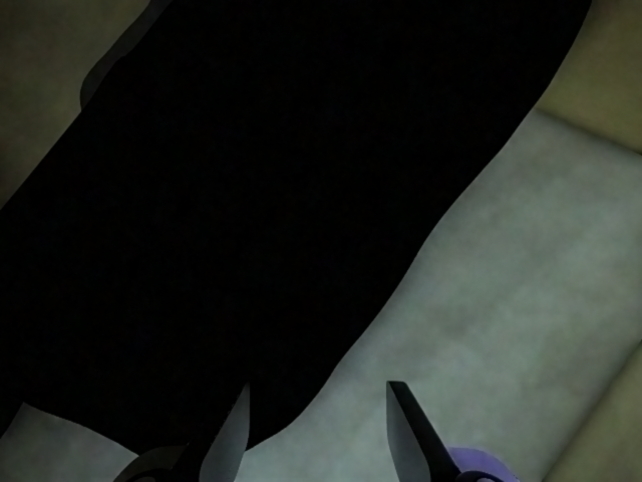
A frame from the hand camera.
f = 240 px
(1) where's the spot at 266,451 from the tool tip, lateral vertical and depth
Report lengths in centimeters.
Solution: left by 4.0 centimeters / down by 9.0 centimeters / forward by 9.3 centimeters
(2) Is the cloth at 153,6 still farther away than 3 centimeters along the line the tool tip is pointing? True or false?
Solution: true
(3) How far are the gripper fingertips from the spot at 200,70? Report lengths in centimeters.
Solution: 18.1 centimeters
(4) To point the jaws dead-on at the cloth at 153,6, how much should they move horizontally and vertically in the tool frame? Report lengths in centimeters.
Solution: left by 11.1 centimeters / up by 22.2 centimeters
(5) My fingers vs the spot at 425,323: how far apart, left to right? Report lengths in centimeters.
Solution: right by 7.5 centimeters
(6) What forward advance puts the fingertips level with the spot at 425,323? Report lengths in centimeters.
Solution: 7.9 centimeters
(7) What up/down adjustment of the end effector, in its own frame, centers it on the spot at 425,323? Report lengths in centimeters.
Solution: up by 0.7 centimeters
